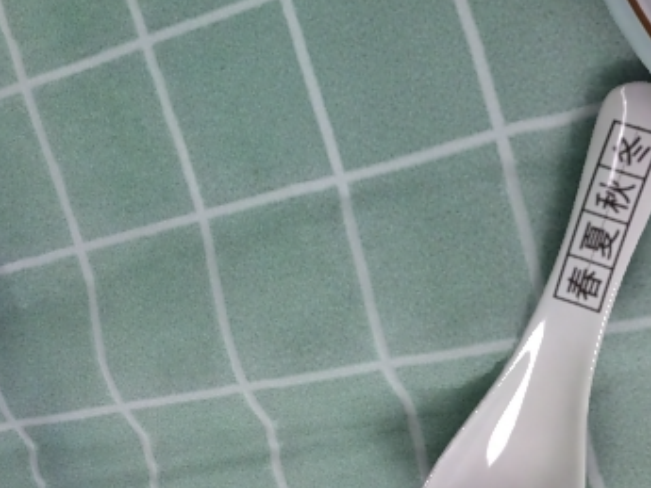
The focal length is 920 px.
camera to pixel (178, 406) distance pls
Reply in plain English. 24.9 cm from the camera.
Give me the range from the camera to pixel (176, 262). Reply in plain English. It's 24.2 cm away.
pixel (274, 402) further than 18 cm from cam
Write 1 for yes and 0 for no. 1
